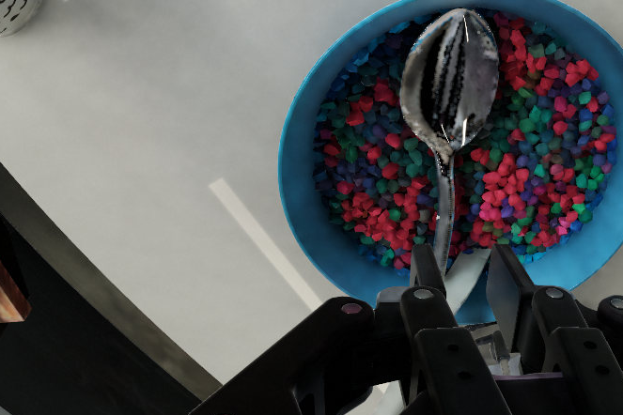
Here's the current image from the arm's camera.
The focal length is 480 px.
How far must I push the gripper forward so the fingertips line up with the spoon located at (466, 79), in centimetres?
That'd be 6 centimetres.
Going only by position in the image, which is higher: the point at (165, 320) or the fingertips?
In the image, the fingertips appear higher than the point at (165, 320).
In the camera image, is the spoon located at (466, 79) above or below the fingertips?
The spoon located at (466, 79) appears above the fingertips in the camera image.
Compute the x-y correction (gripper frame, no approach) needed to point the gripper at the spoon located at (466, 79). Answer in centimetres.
The gripper should go 1 centimetre to the right and 6 centimetres up.
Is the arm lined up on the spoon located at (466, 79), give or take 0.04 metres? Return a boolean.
False
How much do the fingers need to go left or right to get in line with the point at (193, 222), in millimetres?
Around 146 millimetres to the left.
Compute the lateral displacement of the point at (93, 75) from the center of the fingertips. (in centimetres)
Should be 19 centimetres to the left.
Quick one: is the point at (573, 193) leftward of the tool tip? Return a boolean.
False
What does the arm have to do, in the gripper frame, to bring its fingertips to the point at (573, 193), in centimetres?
Measured from the fingertips in the gripper's frame, the point at (573, 193) lies 7 centimetres to the right, 1 centimetre up and 7 centimetres forward.
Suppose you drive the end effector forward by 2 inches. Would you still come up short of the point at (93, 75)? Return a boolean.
True
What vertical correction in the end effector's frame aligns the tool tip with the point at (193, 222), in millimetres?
The TCP, moving up or down in gripper coordinates to center on the point at (193, 222), needs to go 33 millimetres down.
